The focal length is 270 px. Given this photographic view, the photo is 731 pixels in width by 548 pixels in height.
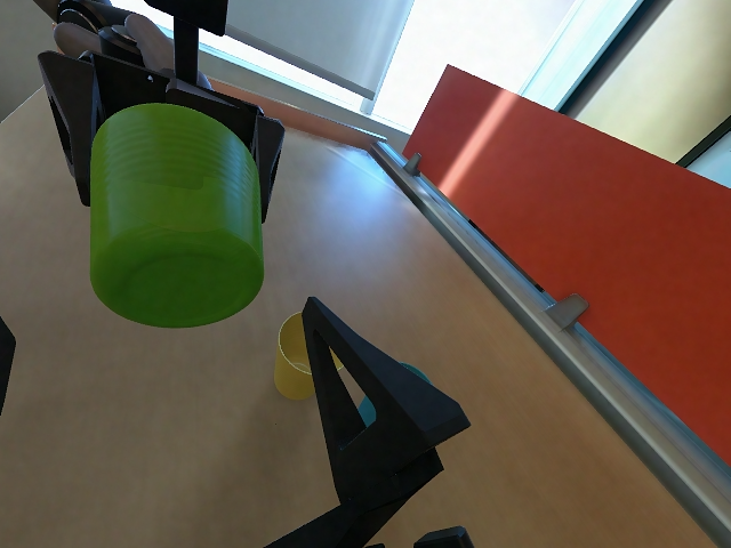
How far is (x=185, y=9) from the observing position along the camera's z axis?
0.156 meters

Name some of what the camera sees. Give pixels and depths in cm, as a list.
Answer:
- green plastic cup (200, 185): 10.3 cm

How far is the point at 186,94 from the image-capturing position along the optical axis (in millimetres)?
166

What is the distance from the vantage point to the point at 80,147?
0.122 metres

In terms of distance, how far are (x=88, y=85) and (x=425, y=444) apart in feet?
0.719

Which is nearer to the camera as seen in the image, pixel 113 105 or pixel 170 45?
pixel 113 105

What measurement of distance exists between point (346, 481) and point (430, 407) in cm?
5.3

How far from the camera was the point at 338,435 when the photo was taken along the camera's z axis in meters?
0.108

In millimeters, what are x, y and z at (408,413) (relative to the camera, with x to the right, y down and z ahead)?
(12, 38, 72)

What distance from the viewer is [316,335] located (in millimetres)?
119

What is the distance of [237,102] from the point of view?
0.639 ft

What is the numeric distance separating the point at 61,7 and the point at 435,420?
0.413 metres

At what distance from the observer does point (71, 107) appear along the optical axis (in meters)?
0.126

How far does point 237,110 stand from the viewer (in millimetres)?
182

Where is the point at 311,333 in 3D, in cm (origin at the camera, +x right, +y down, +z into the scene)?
(-2.4, 2.7, 12.0)

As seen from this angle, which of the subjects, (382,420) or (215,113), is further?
(215,113)

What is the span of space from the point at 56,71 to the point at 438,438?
228 mm

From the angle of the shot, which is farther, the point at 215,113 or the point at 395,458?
the point at 215,113
